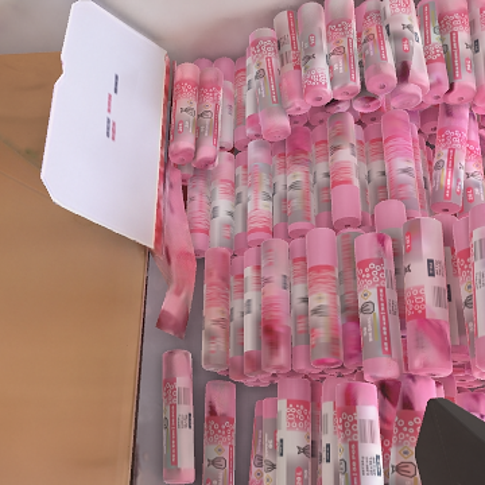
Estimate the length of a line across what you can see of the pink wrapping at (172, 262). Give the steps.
Real size ≈ 14.9 cm
Opposite edges: (167, 198), (179, 338)
Size in the image = √((179 − 167)² + (338 − 198)²) = 141 px
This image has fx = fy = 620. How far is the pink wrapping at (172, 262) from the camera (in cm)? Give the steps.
Distance = focal length × real size / size in the image = 620 × 14.9 / 141 = 65.5 cm
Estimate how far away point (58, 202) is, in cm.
55.6
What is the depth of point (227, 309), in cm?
59.6
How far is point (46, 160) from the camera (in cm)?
55.7
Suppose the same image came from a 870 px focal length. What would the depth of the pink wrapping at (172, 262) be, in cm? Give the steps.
Distance = focal length × real size / size in the image = 870 × 14.9 / 141 = 91.9 cm
